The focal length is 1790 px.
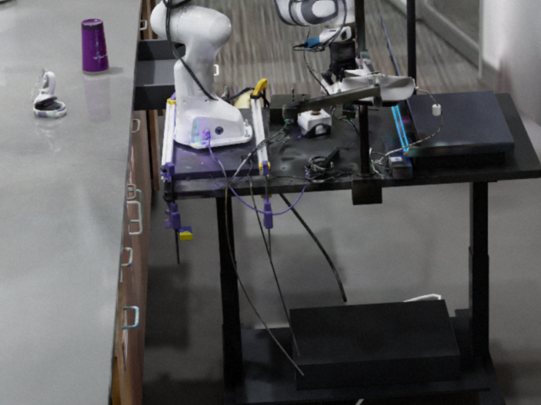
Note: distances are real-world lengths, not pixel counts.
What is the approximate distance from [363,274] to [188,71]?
4.921 feet

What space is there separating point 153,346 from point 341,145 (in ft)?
3.605

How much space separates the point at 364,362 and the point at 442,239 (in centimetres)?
132.8

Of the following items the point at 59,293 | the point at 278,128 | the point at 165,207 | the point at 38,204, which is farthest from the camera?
the point at 165,207

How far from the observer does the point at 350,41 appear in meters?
4.975

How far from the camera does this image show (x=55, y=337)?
386.9 centimetres

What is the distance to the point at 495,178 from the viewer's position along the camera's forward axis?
4865mm

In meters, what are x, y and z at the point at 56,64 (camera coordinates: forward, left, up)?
(5.572, 0.663, 0.429)

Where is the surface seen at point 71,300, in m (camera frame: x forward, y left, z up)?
(4.032, 0.447, -0.221)

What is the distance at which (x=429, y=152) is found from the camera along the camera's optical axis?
4.845 meters

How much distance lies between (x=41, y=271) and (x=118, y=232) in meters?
0.266

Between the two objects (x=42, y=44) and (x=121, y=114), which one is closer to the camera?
(x=121, y=114)

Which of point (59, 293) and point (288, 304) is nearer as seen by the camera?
point (59, 293)

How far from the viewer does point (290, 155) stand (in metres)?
5.035

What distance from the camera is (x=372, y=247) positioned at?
21.062ft

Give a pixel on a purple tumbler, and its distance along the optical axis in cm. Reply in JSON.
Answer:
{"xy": [90, 40], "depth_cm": 541.7}

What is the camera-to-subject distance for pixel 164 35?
195.77 inches

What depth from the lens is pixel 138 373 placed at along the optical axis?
519.8 centimetres
